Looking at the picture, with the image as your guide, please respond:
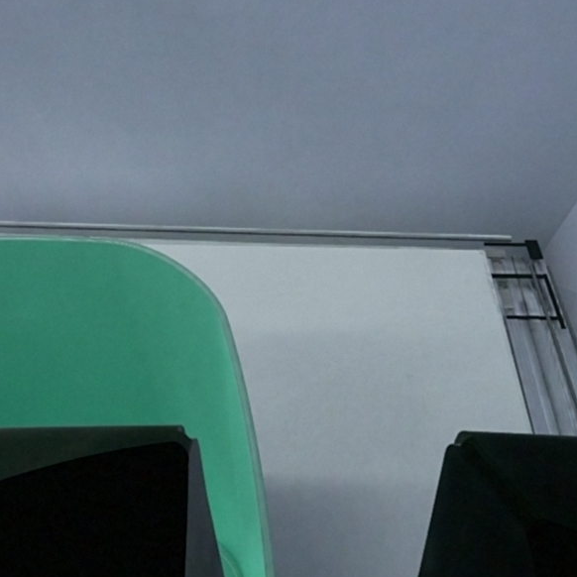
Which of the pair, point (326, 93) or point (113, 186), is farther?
point (113, 186)

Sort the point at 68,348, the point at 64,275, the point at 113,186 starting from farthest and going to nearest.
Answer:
1. the point at 113,186
2. the point at 68,348
3. the point at 64,275

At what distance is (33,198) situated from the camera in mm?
484

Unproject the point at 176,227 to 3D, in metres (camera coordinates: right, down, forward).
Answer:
(-0.114, -0.062, 0.496)

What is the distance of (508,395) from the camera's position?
0.399m

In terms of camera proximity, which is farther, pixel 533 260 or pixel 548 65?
pixel 533 260

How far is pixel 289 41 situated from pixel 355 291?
21.5 centimetres

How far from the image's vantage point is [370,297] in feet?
1.479

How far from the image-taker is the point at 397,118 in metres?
0.398

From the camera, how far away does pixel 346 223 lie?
1.637ft

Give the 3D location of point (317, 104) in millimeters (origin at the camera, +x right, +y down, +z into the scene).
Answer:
(22, -143, 389)

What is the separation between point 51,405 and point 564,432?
0.369 m

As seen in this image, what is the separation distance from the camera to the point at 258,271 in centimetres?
46.8

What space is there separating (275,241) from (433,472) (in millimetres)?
271

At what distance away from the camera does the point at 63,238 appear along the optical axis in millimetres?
145

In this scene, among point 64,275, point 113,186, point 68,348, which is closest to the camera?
point 64,275

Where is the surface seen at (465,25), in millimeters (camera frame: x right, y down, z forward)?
(117, -174, 338)

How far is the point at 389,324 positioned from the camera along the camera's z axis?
43.5cm

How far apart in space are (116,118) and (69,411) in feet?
0.899

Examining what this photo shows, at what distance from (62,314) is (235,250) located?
0.317m

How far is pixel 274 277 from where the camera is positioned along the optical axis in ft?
1.522

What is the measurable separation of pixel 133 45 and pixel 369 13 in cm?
16.6

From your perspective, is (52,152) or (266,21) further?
(52,152)
